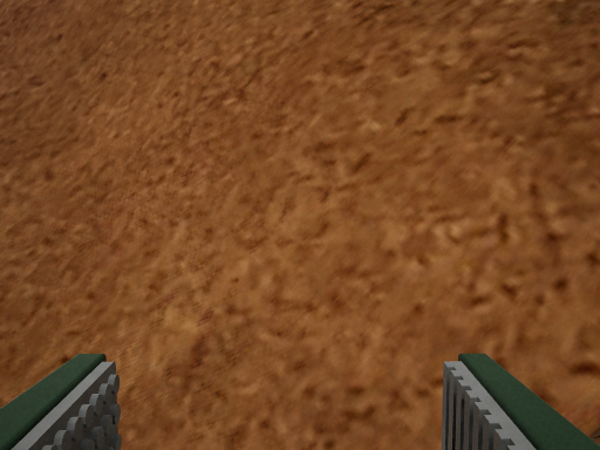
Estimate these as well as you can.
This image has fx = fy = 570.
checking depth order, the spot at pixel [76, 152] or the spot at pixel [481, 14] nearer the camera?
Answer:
the spot at pixel [481, 14]
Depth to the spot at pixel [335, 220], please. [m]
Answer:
0.178 m
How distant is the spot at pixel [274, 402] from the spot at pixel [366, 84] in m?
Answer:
0.107 m
